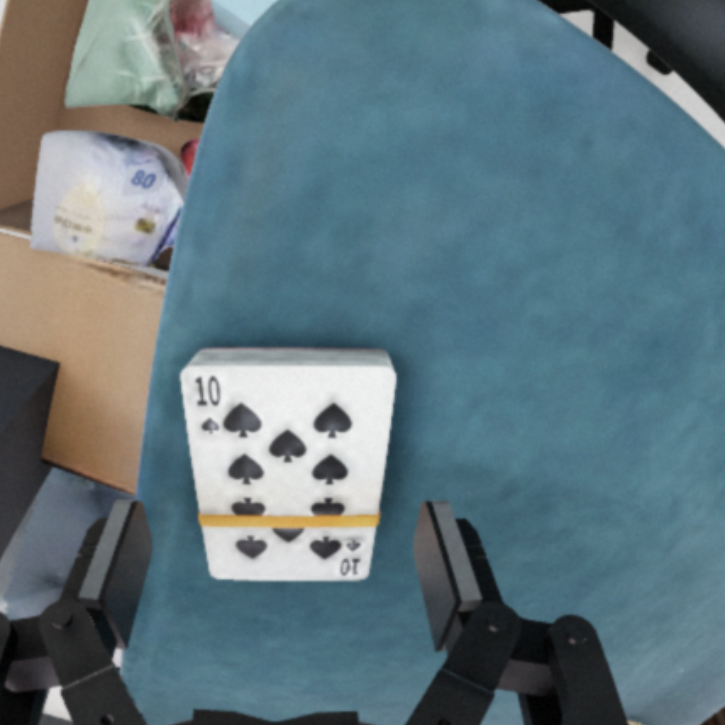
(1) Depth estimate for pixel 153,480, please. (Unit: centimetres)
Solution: 16
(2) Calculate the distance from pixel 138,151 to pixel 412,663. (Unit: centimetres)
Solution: 45
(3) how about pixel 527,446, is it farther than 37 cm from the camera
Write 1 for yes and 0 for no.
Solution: 0
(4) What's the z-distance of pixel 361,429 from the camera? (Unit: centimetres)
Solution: 14
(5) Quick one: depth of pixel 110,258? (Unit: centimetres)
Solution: 43
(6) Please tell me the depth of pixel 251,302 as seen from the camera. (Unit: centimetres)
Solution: 14
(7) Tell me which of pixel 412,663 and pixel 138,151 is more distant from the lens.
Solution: pixel 138,151
